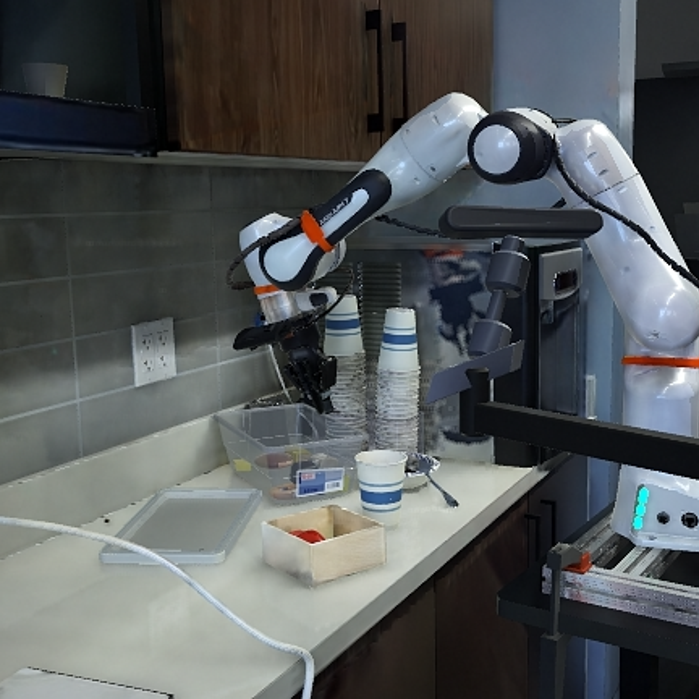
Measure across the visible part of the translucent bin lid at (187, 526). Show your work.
True size ≈ 19.8 cm
Edges: (122, 526), (245, 526)
Size in pixels = 245 - 122 = 123 px
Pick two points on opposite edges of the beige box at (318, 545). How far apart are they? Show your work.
True size ≈ 18.8 cm
Edges: (264, 560), (384, 529)
Size in pixels = sqrt((384 - 264)^2 + (560 - 529)^2) = 124 px
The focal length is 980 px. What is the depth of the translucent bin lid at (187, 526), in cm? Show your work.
Depth = focal length * true size / size in pixels = 980 * 19.8 / 123 = 157.8 cm
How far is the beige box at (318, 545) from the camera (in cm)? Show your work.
Depth = focal length * true size / size in pixels = 980 * 18.8 / 124 = 148.6 cm
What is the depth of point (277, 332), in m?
1.61
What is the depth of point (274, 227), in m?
1.66
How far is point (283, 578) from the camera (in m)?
1.41
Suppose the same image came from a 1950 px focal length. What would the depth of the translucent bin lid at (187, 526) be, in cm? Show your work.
Depth = focal length * true size / size in pixels = 1950 * 19.8 / 123 = 313.9 cm
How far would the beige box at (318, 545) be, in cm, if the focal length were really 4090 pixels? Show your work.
Depth = focal length * true size / size in pixels = 4090 * 18.8 / 124 = 620.1 cm
